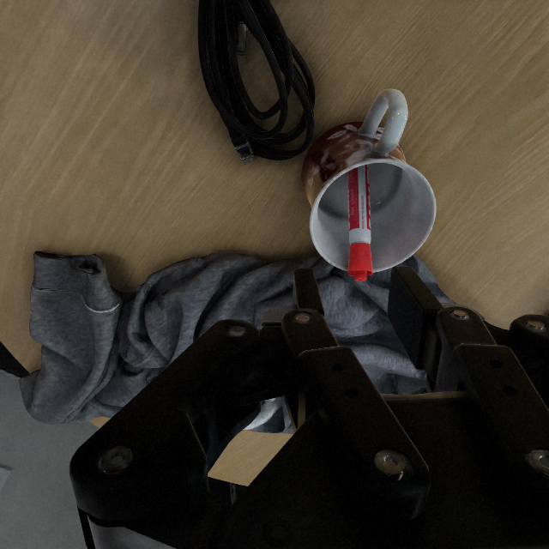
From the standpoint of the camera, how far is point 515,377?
90mm

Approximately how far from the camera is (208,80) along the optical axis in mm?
317

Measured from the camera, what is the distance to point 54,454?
139.8 cm

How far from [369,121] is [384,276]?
0.456ft

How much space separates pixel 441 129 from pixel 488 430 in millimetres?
346

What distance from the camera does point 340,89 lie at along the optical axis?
0.35 metres

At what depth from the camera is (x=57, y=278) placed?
17.53 inches

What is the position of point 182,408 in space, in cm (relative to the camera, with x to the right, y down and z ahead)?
(-1.9, 2.7, 8.9)

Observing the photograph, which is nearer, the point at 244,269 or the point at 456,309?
the point at 456,309

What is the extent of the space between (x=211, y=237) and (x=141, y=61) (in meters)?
0.16

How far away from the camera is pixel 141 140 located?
14.75 inches

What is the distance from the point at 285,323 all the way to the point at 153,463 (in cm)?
5.4

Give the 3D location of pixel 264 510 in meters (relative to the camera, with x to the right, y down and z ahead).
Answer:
(-0.002, 0.038, 0.070)

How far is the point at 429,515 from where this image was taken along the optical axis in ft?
0.23

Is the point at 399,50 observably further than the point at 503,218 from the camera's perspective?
No

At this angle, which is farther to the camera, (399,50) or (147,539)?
(399,50)

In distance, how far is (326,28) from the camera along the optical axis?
1.077 feet
